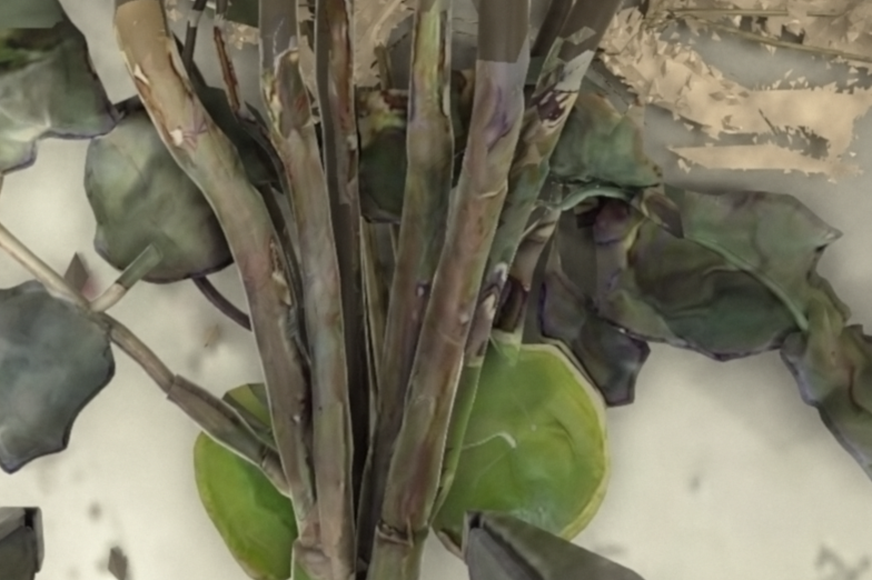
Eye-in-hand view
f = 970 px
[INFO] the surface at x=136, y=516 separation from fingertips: 40 mm
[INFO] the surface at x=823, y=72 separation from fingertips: 83 mm
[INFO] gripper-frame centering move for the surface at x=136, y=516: 18 mm left and 20 mm down
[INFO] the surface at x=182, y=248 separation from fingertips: 27 mm
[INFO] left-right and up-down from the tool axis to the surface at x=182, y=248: 8 mm left and 23 mm up
